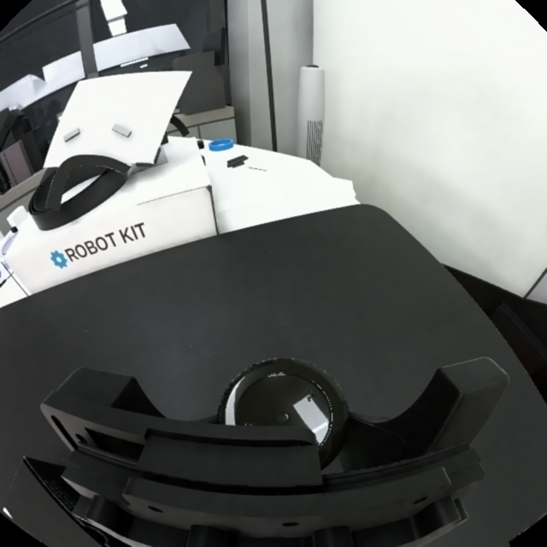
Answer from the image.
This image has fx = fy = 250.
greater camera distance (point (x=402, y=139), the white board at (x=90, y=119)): Point (x=402, y=139)
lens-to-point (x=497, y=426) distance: 16.8 cm
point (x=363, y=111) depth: 119.1 cm
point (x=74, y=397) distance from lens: 3.7 cm
